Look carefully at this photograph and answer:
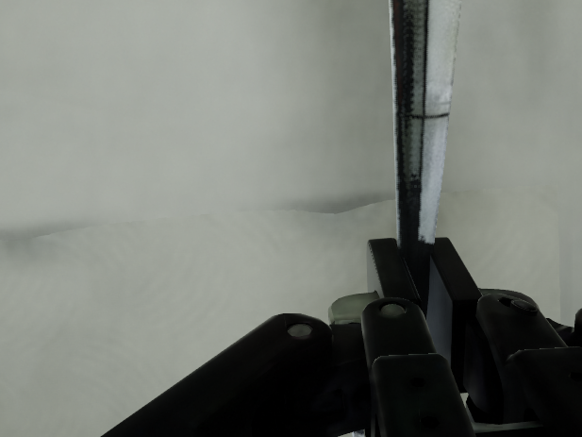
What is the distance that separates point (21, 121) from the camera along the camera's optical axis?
25.2cm

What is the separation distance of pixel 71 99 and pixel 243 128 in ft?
0.22

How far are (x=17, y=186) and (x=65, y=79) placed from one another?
0.156ft

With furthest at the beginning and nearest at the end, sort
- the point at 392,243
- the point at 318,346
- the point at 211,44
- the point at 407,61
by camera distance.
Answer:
the point at 211,44, the point at 392,243, the point at 407,61, the point at 318,346

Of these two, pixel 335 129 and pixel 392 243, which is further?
pixel 335 129

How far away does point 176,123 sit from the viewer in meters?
0.25

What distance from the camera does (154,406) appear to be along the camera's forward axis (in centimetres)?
9.6

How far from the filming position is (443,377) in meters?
0.09

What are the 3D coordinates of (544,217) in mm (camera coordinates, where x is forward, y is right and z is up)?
(258, 103, 0)

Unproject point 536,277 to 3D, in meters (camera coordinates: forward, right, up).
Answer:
(0.263, 0.102, -0.025)

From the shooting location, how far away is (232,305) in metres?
0.27

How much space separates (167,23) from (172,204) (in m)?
0.07

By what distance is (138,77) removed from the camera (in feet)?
0.81

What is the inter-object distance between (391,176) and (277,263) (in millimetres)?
59

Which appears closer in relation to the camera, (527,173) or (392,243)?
(392,243)

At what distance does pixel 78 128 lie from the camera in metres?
0.25

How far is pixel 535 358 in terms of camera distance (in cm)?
9.7

